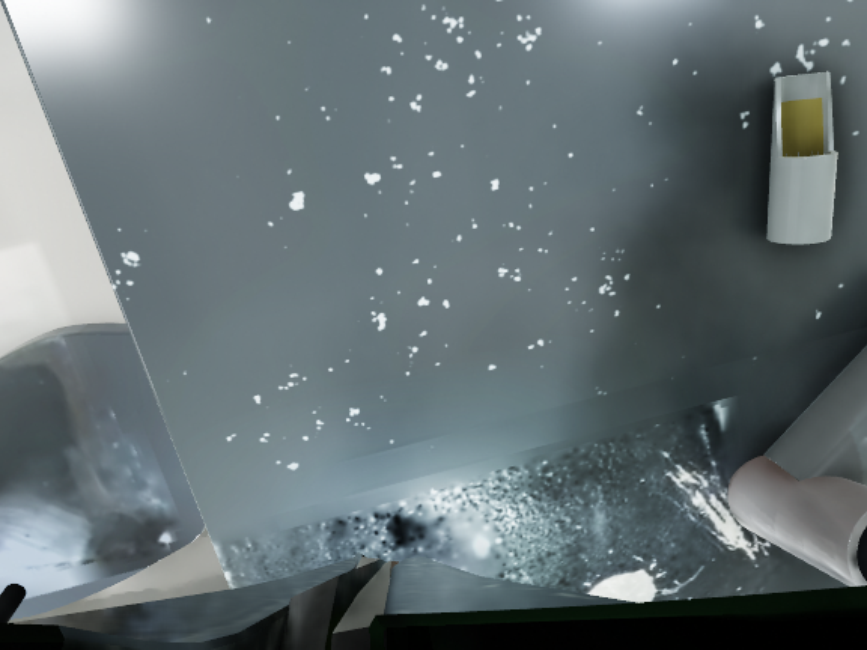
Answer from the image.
**Question:** Tell me how much farther the gripper must advance to line up with the short hollow cylinder @ (792,115). Use inches. Leave out the unit.
**Answer:** 7.5

**Question:** The short hollow cylinder @ (792,115) left of the gripper? (Y/N)
**Answer:** N.

**Question:** Does the robot need to move its hand up or down, as its camera sees things, to point at the short hollow cylinder @ (792,115)?
**Answer:** up

**Question:** For the tool to point directly at pixel (393,72), does it move up or down in the camera picture?
**Answer:** up

**Question:** Report the distance pixel (393,72) lies ahead of the fingertips along the gripper's heading. Use inches. Leave out the unit.
**Answer:** 7.1

**Question:** how far to strafe and how far to raise or lower to aim at pixel (450,109)
Use inches.
**Answer:** 0.6 right, 1.2 up

**Question:** how far is the hand from pixel (851,30) at the finger tips
Use inches. Leave out the unit.
**Answer:** 10.3

**Question:** How far ahead, along the approach direction, is pixel (450,109) from the gripper fingers? Use inches. Leave out the unit.
**Answer:** 7.1

